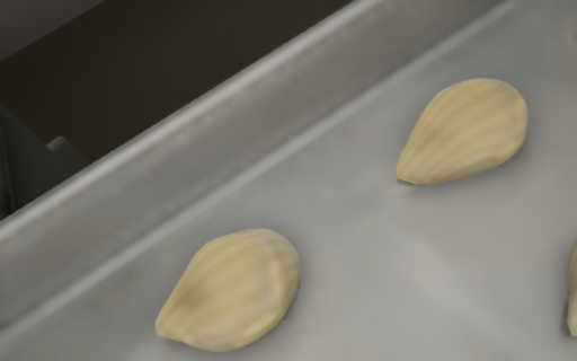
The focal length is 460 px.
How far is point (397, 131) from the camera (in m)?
0.15
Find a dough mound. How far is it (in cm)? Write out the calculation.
Pixel: (491, 108)
Endpoints: (402, 150), (527, 108)
Size in pixels = sqrt((527 - 402)^2 + (150 - 108)^2) = 132 px
Actual size: about 3.4 cm
Distance from the camera = focal length * actual size / size in pixels = 460 * 3.4 / 132 = 11.8 cm
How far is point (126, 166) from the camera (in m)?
0.14
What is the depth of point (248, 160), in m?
0.15
